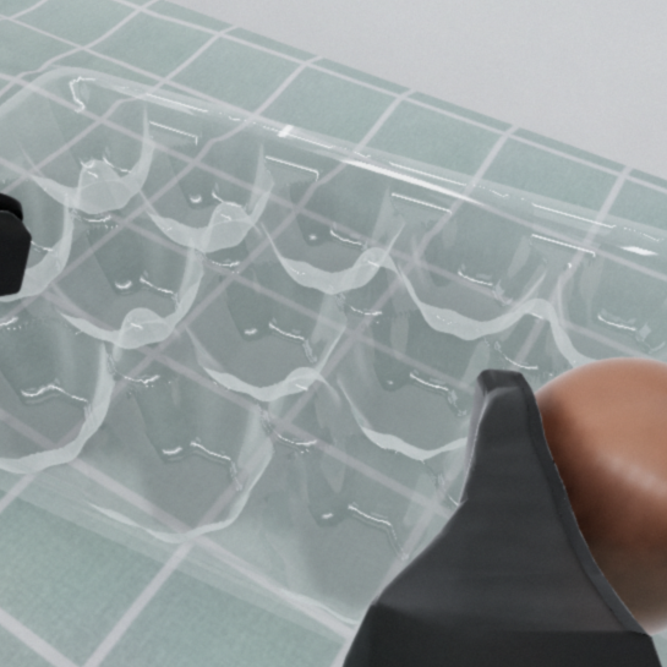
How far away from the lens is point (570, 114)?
28.4cm

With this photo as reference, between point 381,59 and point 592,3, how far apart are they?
94 mm

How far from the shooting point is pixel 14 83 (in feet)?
1.02

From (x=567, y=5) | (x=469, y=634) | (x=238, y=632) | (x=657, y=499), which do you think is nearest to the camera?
(x=469, y=634)

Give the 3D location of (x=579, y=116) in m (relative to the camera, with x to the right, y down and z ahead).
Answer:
(0.095, -0.084, 0.283)

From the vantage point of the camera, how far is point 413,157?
285mm

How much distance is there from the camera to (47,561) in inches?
7.17

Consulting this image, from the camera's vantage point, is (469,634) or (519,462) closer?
(469,634)

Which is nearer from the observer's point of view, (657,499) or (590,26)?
(657,499)

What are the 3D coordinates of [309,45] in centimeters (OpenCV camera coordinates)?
(-1.1, -13.0, 33.3)

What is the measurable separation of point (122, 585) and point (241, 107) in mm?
201

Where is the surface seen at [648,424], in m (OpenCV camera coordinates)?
(0.044, 0.013, 0.103)

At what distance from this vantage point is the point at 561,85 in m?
0.28

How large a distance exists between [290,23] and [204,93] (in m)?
0.05

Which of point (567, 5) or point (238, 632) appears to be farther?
point (567, 5)

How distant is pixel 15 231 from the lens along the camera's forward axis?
18.2cm

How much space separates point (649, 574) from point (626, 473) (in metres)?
0.02

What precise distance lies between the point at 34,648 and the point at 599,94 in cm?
25.3

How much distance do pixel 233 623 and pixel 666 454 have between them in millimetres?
112

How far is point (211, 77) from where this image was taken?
1.049ft

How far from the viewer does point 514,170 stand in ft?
0.91

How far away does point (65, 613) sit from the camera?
0.570 ft

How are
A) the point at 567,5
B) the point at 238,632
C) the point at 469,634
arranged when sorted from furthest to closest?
the point at 567,5 → the point at 238,632 → the point at 469,634
